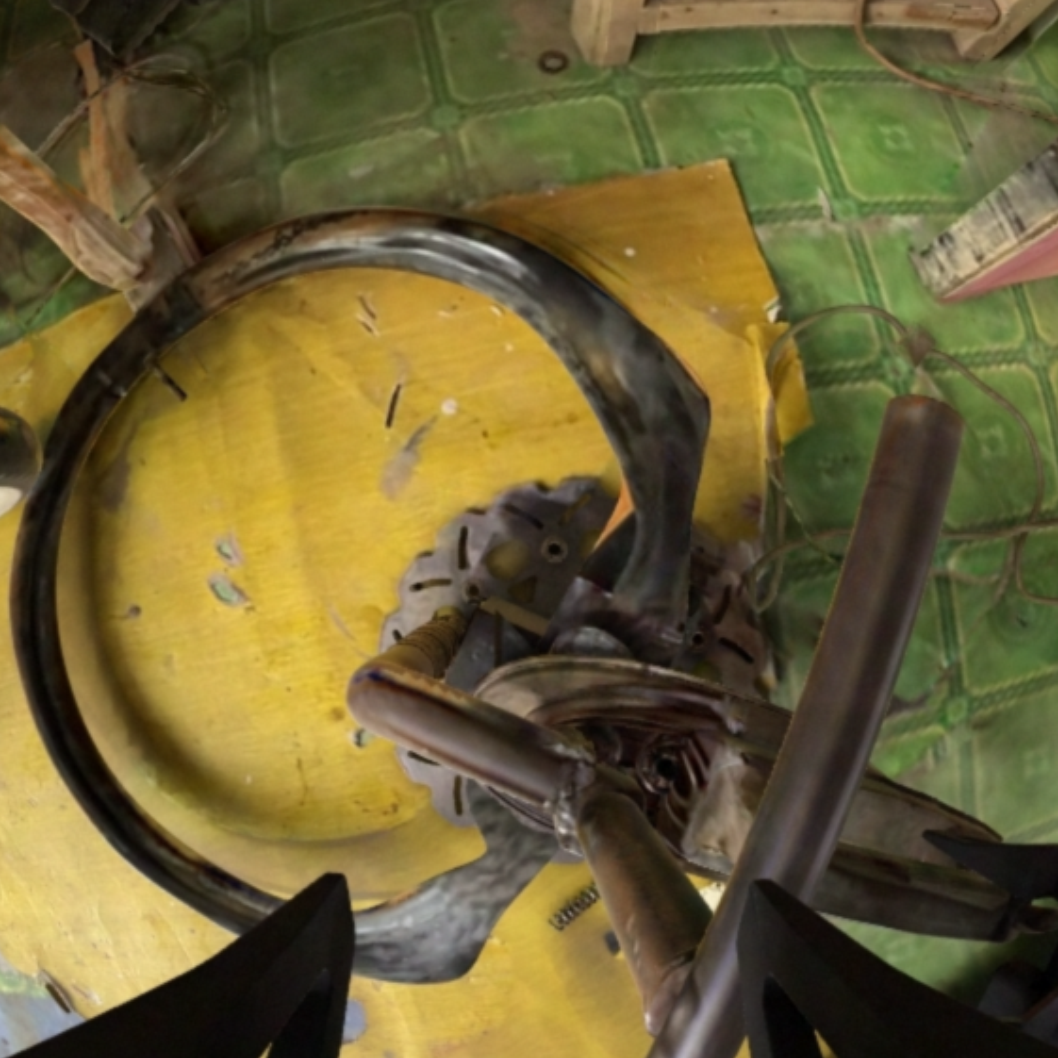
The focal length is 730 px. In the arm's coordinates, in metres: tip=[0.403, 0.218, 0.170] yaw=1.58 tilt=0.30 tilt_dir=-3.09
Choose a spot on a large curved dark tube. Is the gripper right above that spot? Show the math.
Large curved dark tube: at (638, 583)
Where the gripper would land: (545, 661)
Error right in the picture ≈ 0.047 m
Error up in the picture ≈ 0.040 m
Picture right, in the arm's axes = (cos(yaw), sin(yaw)) = (cos(1.58), sin(1.58)) = (-0.009, 1.000)
Picture up, in the arm's axes = (-sin(yaw), cos(yaw)) = (-1.000, -0.009)
Move = error right × picture right + error up × picture up = 0.047 × (-0.009, 1.000) + 0.040 × (-1.000, -0.009) = (-0.040, 0.047) m
Goal = tip + move = (0.403, 0.218) + (-0.040, 0.047) = (0.363, 0.265) m
Distance to move = √((-0.040)² + 0.047²) = 0.062 m
Lined up (within 0.02 m)? 0.062 ≥ 0.02, so no
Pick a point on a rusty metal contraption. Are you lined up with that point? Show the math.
Rusty metal contraption: at (702, 981)
Where the gripper would land: (545, 661)
Error right in the picture ≈ 0.030 m
Error up in the picture ≈ -0.025 m
Picture right, in the arm's axes = (cos(yaw), sin(yaw)) = (cos(1.58), sin(1.58)) = (-0.009, 1.000)
Picture up, in the arm's axes = (-sin(yaw), cos(yaw)) = (-1.000, -0.009)
Move = error right × picture right + error up × picture up = 0.030 × (-0.009, 1.000) + (-0.025) × (-1.000, -0.009) = (0.025, 0.030) m
Goal = tip + move = (0.403, 0.218) + (0.025, 0.030) = (0.428, 0.248) m
Distance to move = √(0.025² + 0.030²) = 0.039 m
Lined up (within 0.02 m)? 0.039 ≥ 0.02, so no
